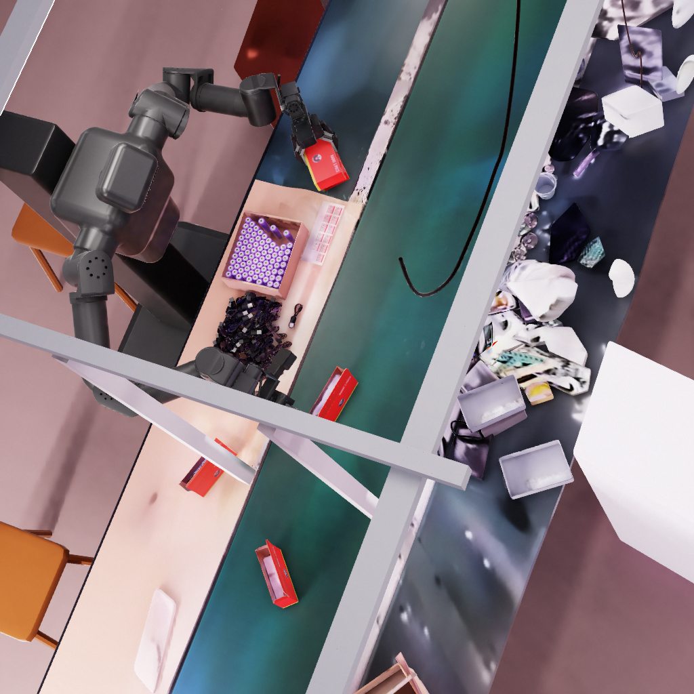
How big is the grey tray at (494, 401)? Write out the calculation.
Physical size ≈ 15.8 cm
Opposite edges: (462, 415), (521, 392)
Apparent size = sqrt((521 - 462)^2 + (415 - 392)^2) = 63 px
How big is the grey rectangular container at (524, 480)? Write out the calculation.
Physical size ≈ 16.0 cm
Opposite edges: (504, 479), (566, 460)
Apparent size = sqrt((566 - 504)^2 + (479 - 460)^2) = 65 px
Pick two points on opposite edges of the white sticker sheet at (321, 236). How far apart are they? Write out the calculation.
Physical size ≈ 18.4 cm
Opposite edges: (311, 262), (334, 203)
Apparent size = sqrt((334 - 311)^2 + (262 - 203)^2) = 63 px
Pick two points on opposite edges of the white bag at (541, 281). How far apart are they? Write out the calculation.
Physical size ≈ 13.1 cm
Opposite edges: (523, 303), (555, 264)
Apparent size = sqrt((555 - 523)^2 + (303 - 264)^2) = 50 px
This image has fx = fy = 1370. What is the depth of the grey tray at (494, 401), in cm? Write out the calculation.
Distance from the camera = focal length * physical size / apparent size = 1370 * 15.8 / 63 = 343.6 cm
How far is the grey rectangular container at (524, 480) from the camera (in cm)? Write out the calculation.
Distance from the camera = focal length * physical size / apparent size = 1370 * 16.0 / 65 = 337.2 cm
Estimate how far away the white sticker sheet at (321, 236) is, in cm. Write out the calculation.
Distance from the camera = focal length * physical size / apparent size = 1370 * 18.4 / 63 = 400.1 cm
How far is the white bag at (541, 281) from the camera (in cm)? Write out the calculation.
Distance from the camera = focal length * physical size / apparent size = 1370 * 13.1 / 50 = 358.9 cm
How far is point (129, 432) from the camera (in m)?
4.60
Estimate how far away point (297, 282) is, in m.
3.79
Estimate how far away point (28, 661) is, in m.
4.43
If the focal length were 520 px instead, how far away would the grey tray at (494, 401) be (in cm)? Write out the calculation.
Distance from the camera = focal length * physical size / apparent size = 520 * 15.8 / 63 = 130.4 cm
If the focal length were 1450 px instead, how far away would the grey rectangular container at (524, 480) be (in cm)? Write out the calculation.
Distance from the camera = focal length * physical size / apparent size = 1450 * 16.0 / 65 = 356.9 cm
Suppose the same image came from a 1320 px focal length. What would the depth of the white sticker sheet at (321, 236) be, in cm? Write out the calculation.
Distance from the camera = focal length * physical size / apparent size = 1320 * 18.4 / 63 = 385.5 cm
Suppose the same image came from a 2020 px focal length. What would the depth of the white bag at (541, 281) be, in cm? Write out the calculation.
Distance from the camera = focal length * physical size / apparent size = 2020 * 13.1 / 50 = 529.2 cm
